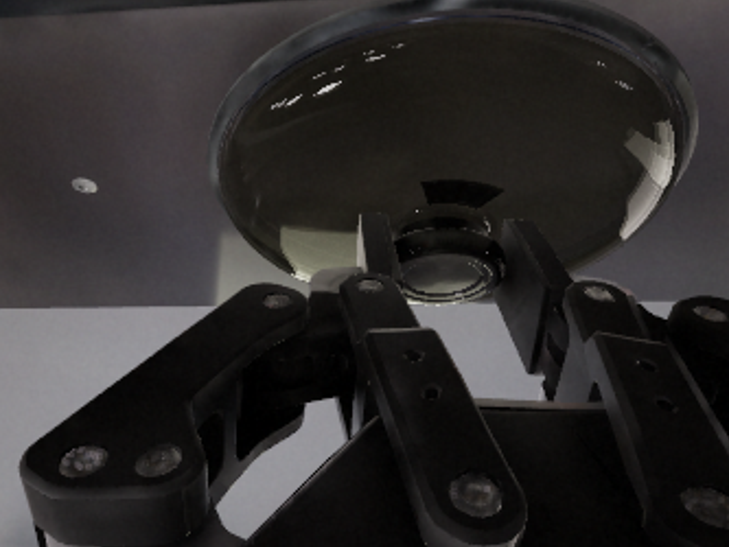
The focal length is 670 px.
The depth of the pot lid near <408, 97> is 14 cm.
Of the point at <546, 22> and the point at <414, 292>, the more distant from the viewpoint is the point at <414, 292>.
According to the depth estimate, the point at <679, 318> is 12 cm from the camera.
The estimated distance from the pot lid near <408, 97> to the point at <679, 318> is 6 cm.
